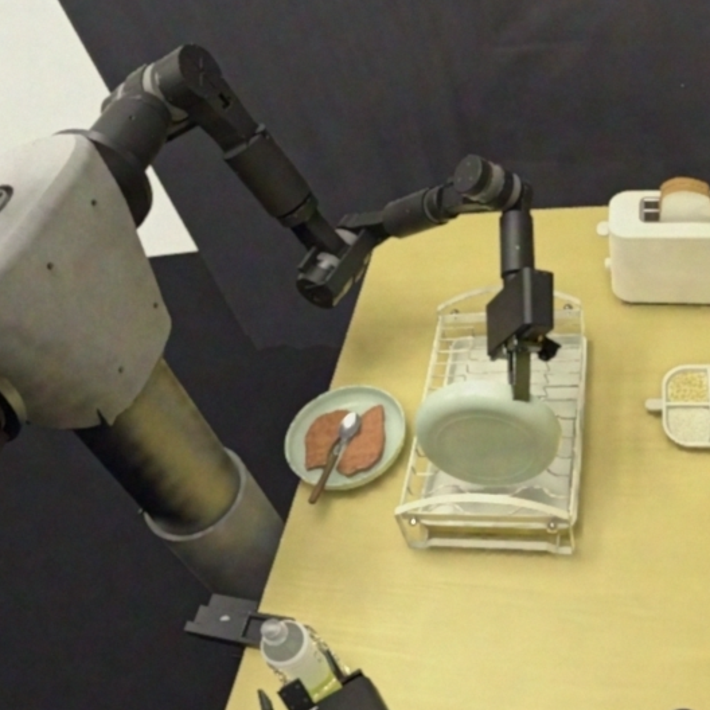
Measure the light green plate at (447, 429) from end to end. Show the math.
Actual size ≈ 19.7 cm
Edge pixels: (415, 433), (562, 433)
Size in the image = 562 - 415 = 147 px
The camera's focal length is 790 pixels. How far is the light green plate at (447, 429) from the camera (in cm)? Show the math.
Depth = focal length * actual size / size in the image = 790 * 19.7 / 147 = 105.9 cm
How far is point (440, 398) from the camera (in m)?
0.998
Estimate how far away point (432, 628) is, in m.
1.041
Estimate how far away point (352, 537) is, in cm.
118.2
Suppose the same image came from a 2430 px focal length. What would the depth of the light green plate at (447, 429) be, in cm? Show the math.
Depth = focal length * actual size / size in the image = 2430 * 19.7 / 147 = 325.7 cm
